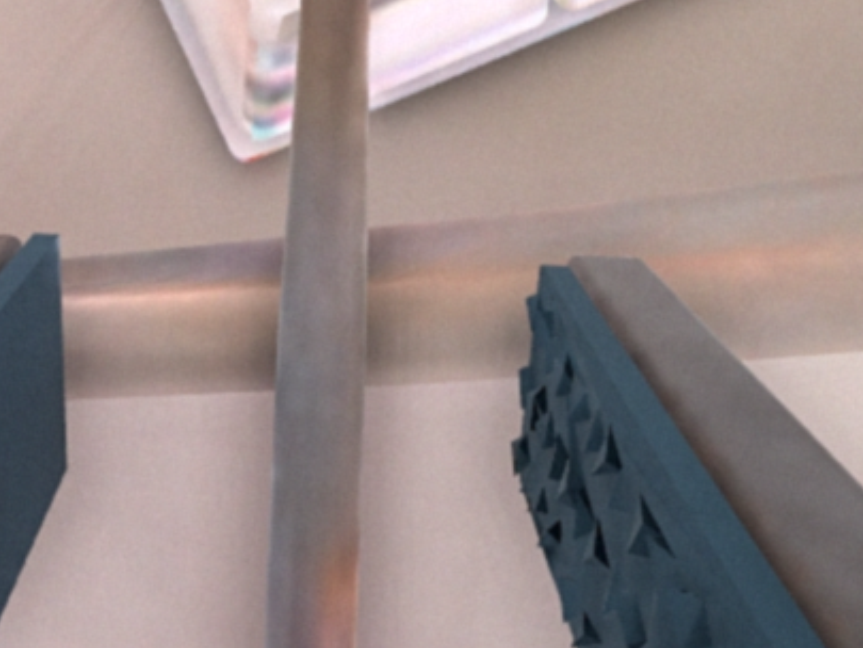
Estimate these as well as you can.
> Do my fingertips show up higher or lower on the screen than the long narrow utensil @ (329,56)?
Lower.
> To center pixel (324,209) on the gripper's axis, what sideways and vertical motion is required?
0.3 centimeters right, 1.0 centimeters up.
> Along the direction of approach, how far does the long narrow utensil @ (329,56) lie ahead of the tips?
Around 1.6 centimeters.
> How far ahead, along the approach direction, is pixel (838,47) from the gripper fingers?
Around 22.4 centimeters.
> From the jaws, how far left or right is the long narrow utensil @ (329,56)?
0.3 centimeters right.
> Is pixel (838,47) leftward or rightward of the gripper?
Right.
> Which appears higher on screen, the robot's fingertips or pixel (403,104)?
Pixel (403,104).
